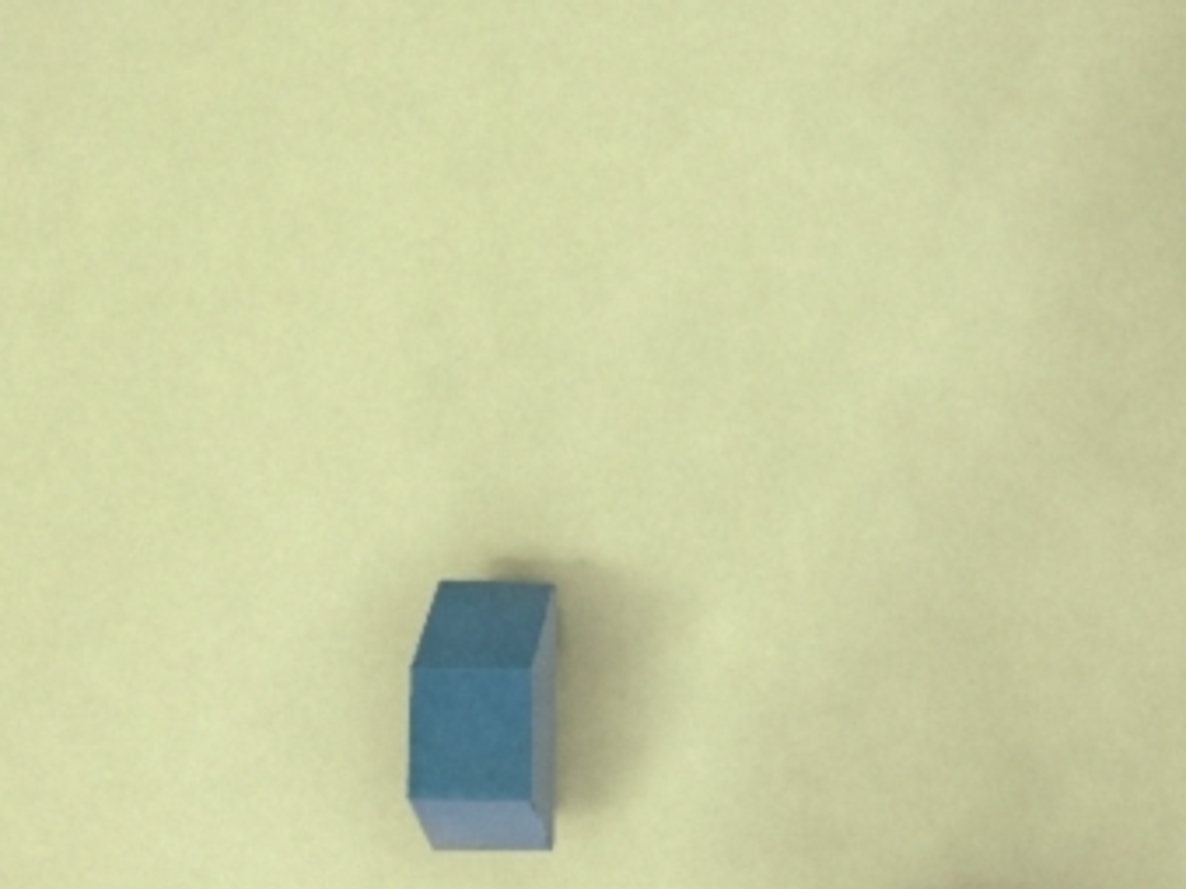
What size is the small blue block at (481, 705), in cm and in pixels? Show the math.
Physical size ≈ 2.1 cm
Opposite edges: (481, 581), (481, 850)
Size in pixels = 850 − 581 = 269 px
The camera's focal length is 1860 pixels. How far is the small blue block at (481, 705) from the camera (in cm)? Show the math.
Depth = focal length × physical size / size in pixels = 1860 × 2.1 / 269 = 14.5 cm
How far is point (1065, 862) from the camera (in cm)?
16.2
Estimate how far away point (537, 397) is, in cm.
16.6
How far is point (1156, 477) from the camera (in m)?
0.165
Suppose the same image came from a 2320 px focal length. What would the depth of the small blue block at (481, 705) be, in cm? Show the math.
Depth = focal length × physical size / size in pixels = 2320 × 2.1 / 269 = 18.1 cm
